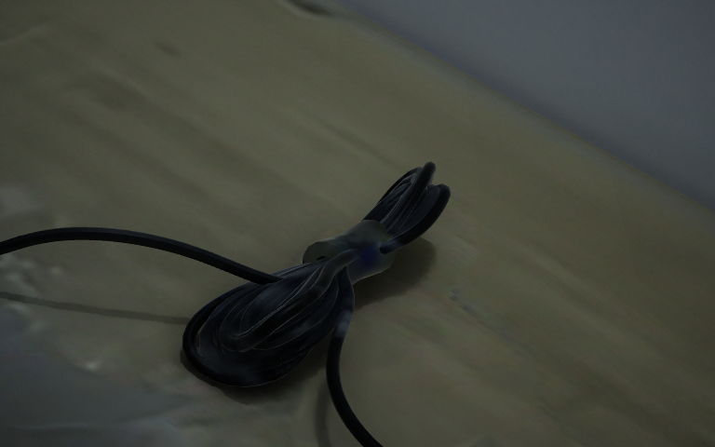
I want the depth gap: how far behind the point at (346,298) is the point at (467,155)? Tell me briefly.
Looks like 10.9 centimeters.
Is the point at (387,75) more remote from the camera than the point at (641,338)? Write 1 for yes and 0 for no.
1
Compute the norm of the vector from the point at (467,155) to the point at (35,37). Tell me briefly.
About 11.8 centimeters apart.
